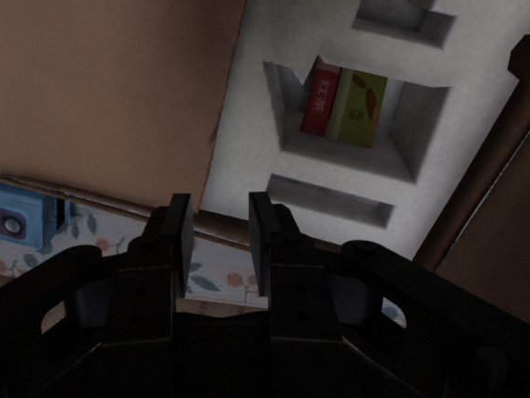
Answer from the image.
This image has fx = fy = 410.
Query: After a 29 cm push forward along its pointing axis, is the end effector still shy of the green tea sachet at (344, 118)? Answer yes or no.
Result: no
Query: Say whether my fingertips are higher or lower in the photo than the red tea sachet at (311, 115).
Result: In the photo, the fingertips appear lower than the red tea sachet at (311, 115).
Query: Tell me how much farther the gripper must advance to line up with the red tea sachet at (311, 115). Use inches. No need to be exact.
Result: Approx. 6 in.
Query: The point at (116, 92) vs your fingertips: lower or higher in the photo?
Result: The point at (116, 92) is higher in the photo.
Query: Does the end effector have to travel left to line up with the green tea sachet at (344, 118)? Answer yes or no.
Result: no
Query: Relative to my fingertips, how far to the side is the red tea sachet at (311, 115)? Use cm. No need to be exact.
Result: Close to 7 cm right.
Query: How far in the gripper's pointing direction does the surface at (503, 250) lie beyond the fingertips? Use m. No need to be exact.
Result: Approximately 0.05 m.
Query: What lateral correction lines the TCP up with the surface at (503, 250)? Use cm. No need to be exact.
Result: Maybe 14 cm right.
